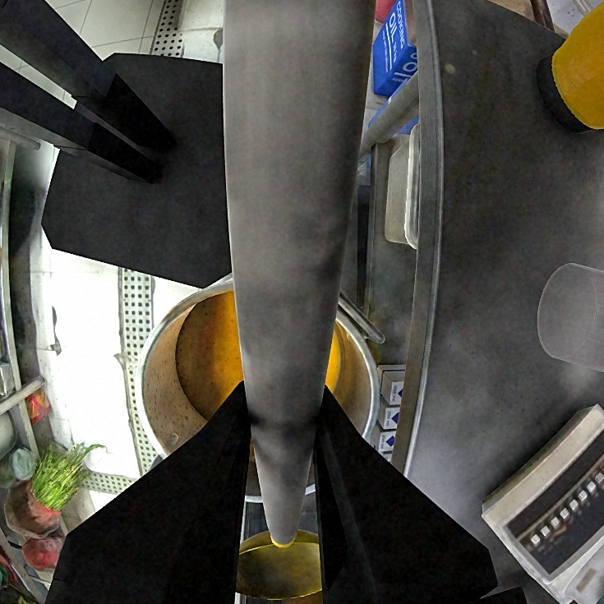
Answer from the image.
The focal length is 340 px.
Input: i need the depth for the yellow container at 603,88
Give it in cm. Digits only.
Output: 14.3
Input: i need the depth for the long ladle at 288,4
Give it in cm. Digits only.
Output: 3.0
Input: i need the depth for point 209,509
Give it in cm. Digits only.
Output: 5.3
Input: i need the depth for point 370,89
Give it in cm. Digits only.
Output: 102.8
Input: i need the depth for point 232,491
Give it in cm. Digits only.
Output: 8.6
